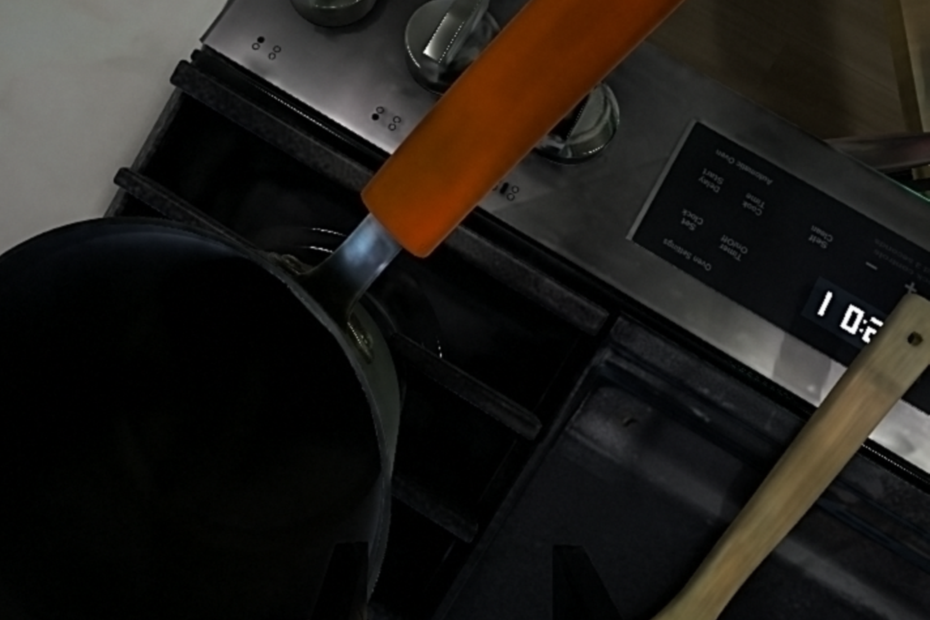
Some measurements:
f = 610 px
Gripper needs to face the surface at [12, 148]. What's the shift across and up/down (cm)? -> 24.7 cm to the left, 13.4 cm up
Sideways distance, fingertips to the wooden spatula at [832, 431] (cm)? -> 18.1 cm to the right
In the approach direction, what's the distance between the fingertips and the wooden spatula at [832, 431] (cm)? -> 14.2 cm
